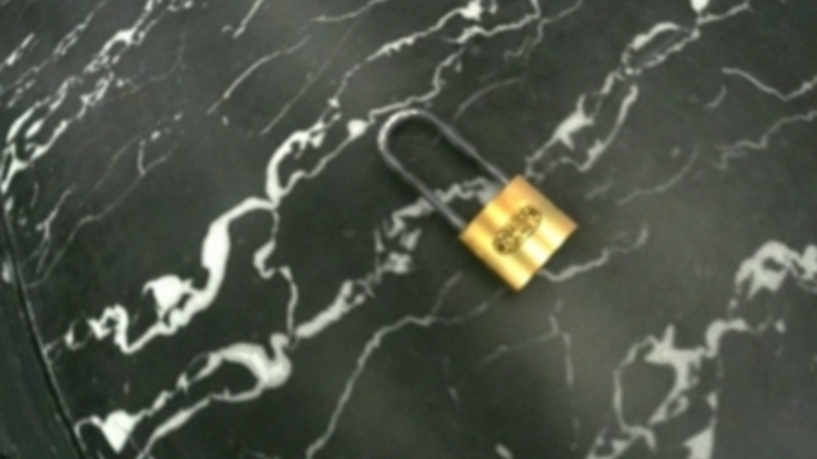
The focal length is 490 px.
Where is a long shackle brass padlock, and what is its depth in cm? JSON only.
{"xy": [520, 218], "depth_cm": 15.2}
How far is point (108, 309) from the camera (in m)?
0.157
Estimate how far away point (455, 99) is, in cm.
17.9
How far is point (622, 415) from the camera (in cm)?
14.2
